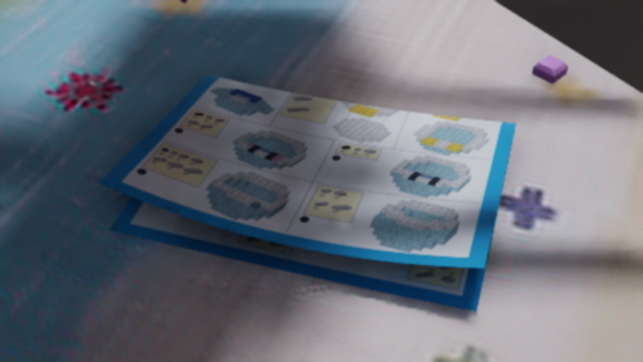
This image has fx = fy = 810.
How much distance lies between the blue edged instruction sheet at <298, 189> and the small purple brick at <555, 69>, point to point in cm? 10.0 cm
how far away is the small purple brick at <555, 69> from the camera in this shot
Answer in cm. 26.2 cm
Is the spot at <423, 78> nearer the camera than the blue edged instruction sheet at <298, 189>, or is it the reverse? The blue edged instruction sheet at <298, 189>
How far away from the viewer does the spot at <214, 29> sit in cm? 29.2 cm
camera to the spot at <308, 94> distance pls
Answer in cm. 26.3 cm
From the camera, how far is the spot at <386, 58> in cm? 27.7 cm
In terms of distance from the camera, does the spot at <337, 15> exceed the spot at <268, 109>? Answer yes or no. Yes
